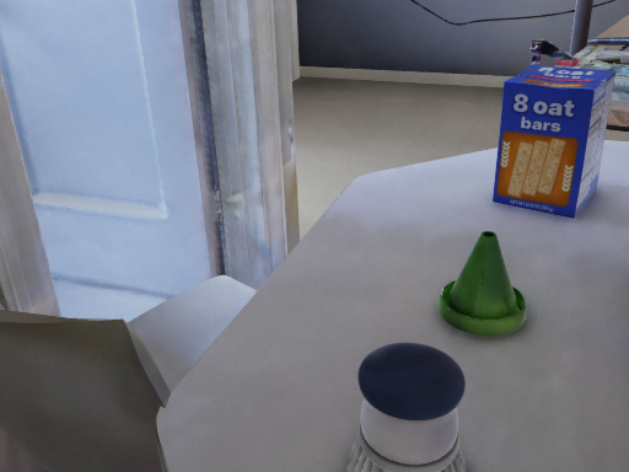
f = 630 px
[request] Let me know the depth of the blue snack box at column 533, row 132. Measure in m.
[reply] 0.65m
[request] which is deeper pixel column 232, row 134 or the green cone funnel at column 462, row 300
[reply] pixel column 232, row 134
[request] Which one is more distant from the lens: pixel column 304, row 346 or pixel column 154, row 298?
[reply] pixel column 154, row 298
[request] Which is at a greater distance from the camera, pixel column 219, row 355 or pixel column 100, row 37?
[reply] pixel column 100, row 37
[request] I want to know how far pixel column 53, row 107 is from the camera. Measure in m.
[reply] 1.76m
